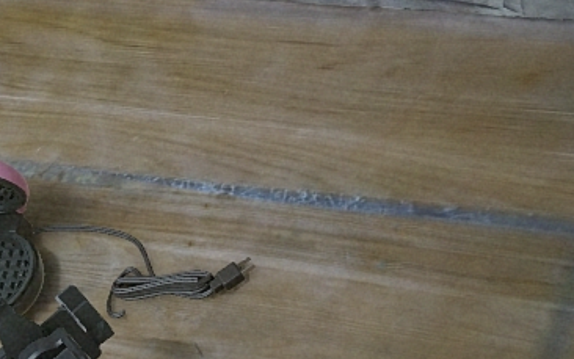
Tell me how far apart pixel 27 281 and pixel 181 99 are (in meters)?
0.292

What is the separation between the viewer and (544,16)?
212.0 centimetres

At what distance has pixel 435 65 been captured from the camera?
2.147m

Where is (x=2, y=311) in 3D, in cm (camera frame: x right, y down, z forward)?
(-27.8, 12.9, 188.4)

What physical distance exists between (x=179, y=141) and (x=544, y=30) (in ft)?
1.428

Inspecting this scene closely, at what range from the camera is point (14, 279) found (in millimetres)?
2149

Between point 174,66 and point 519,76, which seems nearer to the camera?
point 519,76

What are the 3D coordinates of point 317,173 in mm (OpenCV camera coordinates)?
(33, -7, 2122)

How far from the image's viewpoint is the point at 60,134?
2.299 m

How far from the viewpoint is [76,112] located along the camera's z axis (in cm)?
231.0

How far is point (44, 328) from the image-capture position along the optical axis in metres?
1.898

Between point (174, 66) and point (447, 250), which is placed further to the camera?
point (174, 66)

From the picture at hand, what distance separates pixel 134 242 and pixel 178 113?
17.8 cm

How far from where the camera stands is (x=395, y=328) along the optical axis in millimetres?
1971

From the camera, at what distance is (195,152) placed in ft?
7.230

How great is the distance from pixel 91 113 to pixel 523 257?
600 millimetres

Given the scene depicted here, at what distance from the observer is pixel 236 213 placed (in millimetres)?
2131

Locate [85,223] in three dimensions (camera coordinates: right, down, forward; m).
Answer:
(-0.230, 0.050, 2.204)

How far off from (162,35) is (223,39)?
87 mm

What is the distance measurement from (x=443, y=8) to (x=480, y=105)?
15.1 cm
